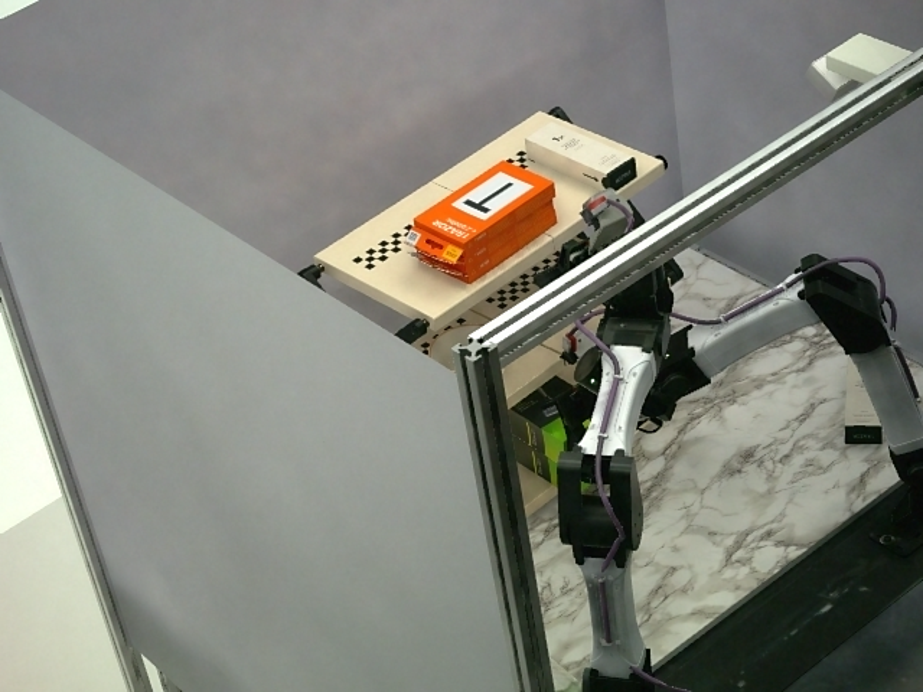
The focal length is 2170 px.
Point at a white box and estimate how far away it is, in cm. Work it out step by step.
Pixel: (581, 152)
Edge pixels: (572, 177), (589, 138)
Size in the image = sqrt((589 - 572)**2 + (177 - 138)**2) = 43 px
True size ~ 6.4 cm
Depth = focal length * true size / size in the image = 2170 * 6.4 / 43 = 323.0 cm
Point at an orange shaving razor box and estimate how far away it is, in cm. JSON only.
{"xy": [531, 218], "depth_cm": 297.2}
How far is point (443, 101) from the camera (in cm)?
325.6
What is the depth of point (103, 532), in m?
3.12
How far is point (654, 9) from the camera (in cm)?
348.8
